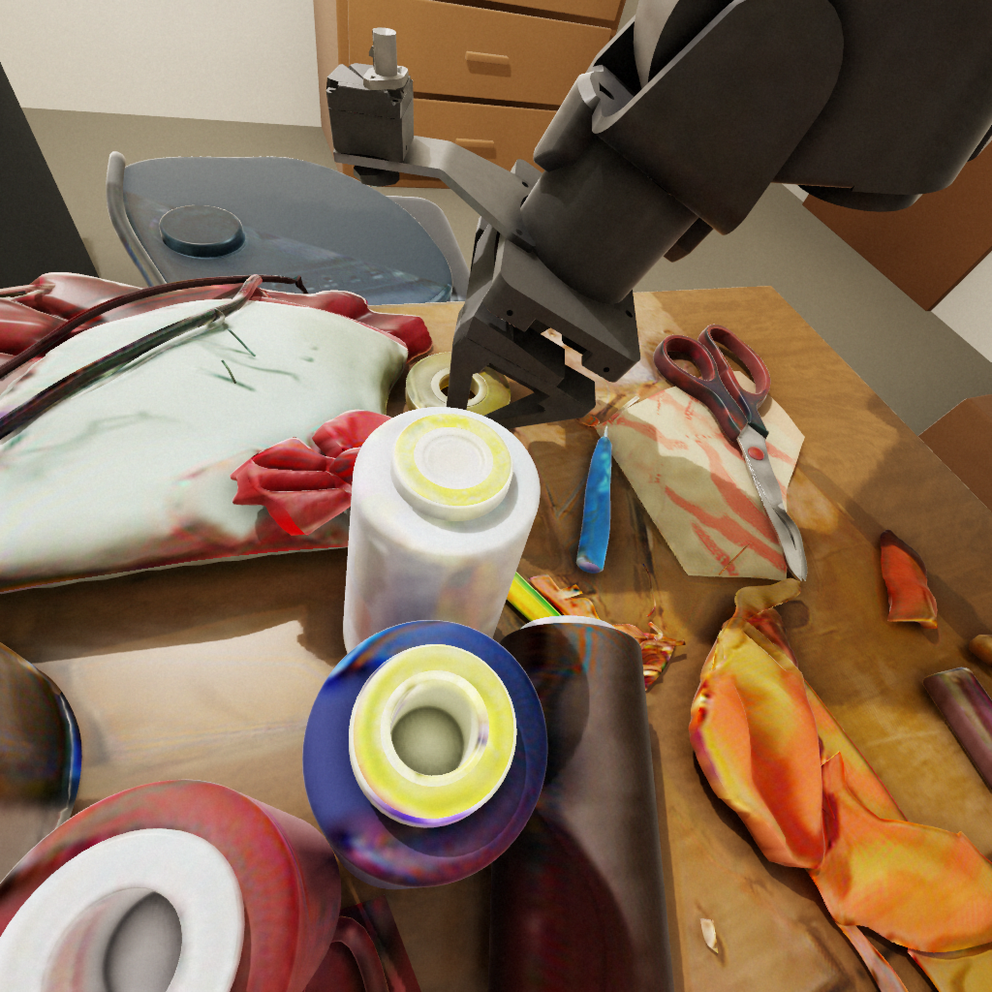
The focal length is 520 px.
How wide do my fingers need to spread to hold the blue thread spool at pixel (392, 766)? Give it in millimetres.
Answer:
45 mm
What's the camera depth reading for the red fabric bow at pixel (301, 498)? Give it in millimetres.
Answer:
174 mm
